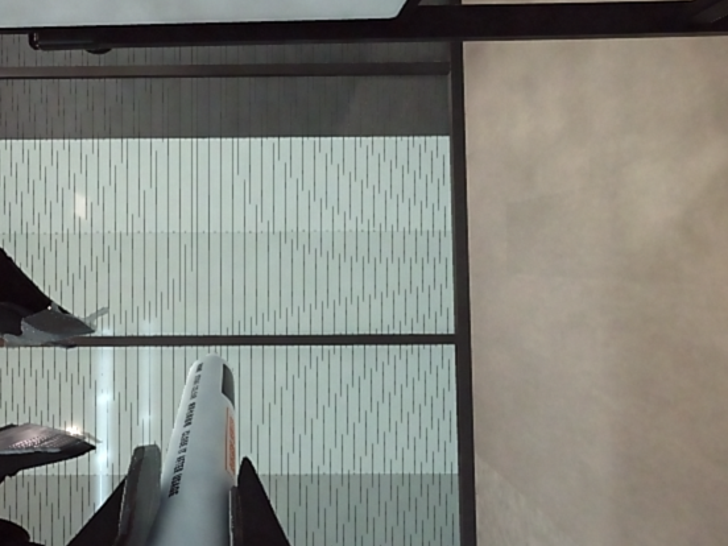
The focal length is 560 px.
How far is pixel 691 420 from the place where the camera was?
4.192ft

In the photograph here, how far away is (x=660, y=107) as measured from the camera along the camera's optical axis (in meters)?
1.350

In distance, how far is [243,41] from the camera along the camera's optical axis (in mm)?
699

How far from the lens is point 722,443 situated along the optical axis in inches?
47.48

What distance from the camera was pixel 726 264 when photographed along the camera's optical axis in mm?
1190

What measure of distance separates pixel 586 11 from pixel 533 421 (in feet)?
4.622

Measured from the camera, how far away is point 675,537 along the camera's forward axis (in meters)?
1.325

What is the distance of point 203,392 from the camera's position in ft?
0.467

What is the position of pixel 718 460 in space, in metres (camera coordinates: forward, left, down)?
(1.216, -0.640, 0.353)

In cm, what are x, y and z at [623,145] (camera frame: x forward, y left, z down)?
(147.2, -58.4, -30.3)

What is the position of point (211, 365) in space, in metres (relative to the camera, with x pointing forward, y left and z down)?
(0.166, 0.048, 0.028)

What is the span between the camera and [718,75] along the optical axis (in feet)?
3.938

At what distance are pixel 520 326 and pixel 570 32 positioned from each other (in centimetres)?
133.1

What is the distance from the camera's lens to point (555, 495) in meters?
1.792
